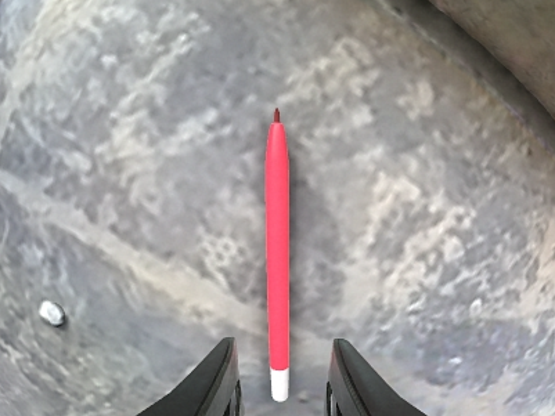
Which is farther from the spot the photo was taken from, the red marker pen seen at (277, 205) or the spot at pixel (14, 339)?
spot at pixel (14, 339)
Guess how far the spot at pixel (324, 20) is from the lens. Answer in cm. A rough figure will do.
12
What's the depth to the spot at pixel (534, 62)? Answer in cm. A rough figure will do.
11
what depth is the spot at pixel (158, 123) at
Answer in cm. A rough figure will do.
13
